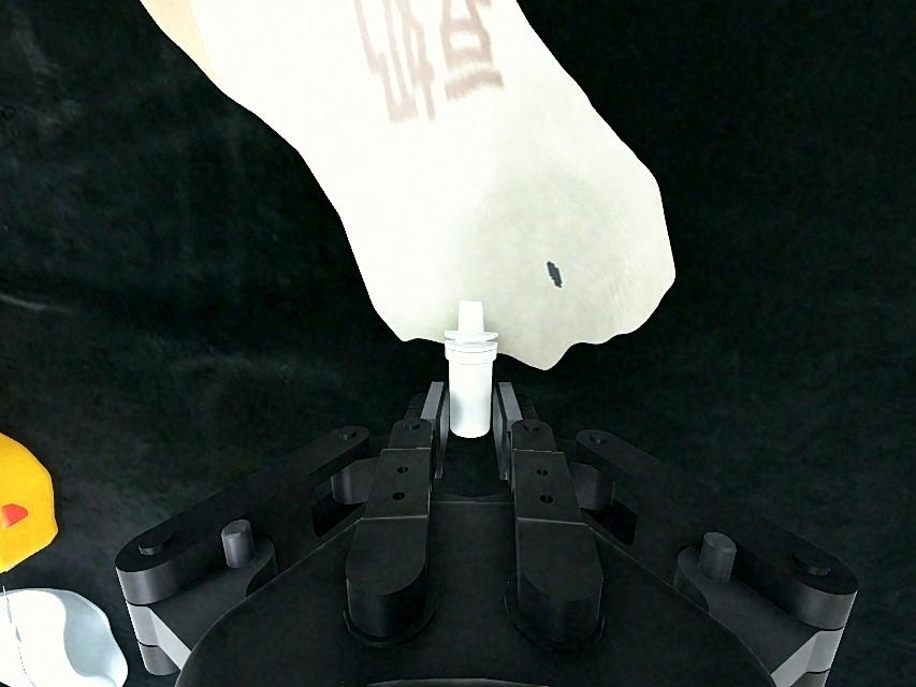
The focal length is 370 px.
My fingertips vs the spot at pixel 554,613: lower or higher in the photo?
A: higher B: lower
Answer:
A
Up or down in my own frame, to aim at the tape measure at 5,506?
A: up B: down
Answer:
B
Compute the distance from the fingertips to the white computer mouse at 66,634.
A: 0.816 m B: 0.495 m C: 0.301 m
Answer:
C
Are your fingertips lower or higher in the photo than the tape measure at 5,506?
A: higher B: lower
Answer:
A
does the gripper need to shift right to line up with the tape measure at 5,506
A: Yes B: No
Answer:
B
